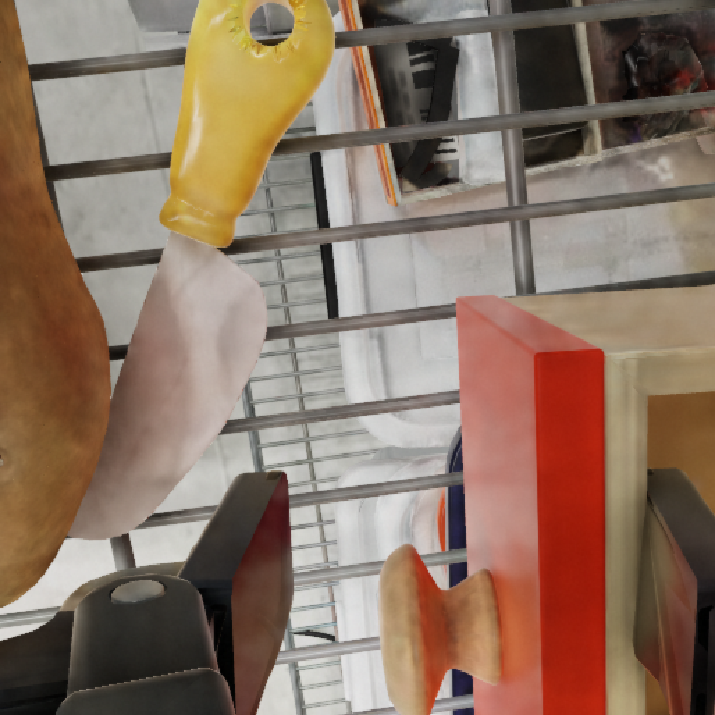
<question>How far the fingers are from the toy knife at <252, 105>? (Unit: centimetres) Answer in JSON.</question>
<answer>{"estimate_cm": 10.0}</answer>
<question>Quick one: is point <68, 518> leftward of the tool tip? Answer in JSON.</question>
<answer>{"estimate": true}</answer>
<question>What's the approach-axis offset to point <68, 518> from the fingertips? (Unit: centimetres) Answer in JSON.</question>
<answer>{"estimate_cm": 4.5}</answer>
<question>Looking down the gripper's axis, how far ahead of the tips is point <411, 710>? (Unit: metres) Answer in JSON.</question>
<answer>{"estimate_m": 0.010}</answer>
